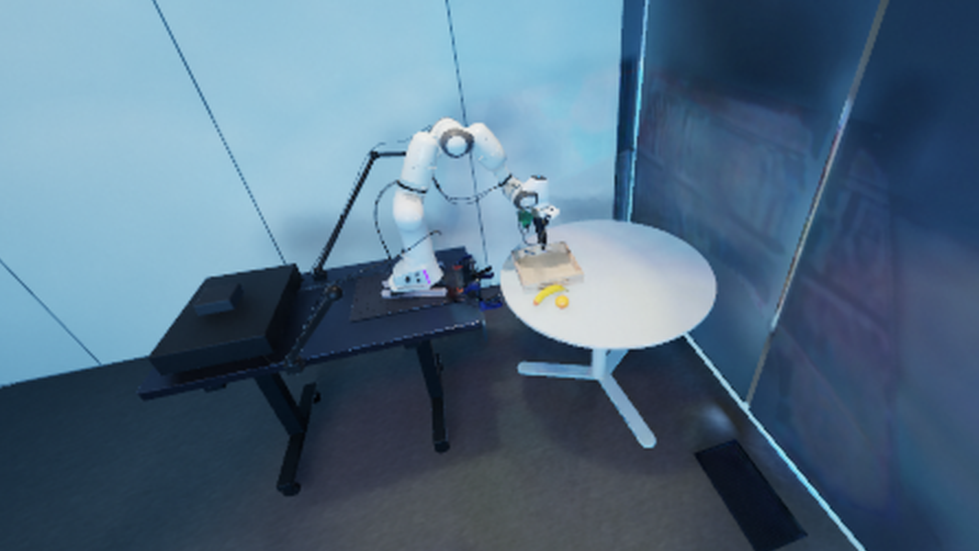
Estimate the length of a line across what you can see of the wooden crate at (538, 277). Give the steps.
Physical span ≈ 29.2 cm
Edges: (516, 273), (576, 261)
Apparent span = √((576 - 516)² + (273 - 261)²) = 61 px
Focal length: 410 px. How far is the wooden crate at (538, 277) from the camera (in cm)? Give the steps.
Depth = focal length × physical span / apparent span = 410 × 29.2 / 61 = 196.3 cm
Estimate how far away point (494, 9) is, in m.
2.145
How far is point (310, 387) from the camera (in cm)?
220.3
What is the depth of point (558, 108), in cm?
251.7
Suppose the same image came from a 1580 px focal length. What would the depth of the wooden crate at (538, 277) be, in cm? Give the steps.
Depth = focal length × physical span / apparent span = 1580 × 29.2 / 61 = 756.3 cm
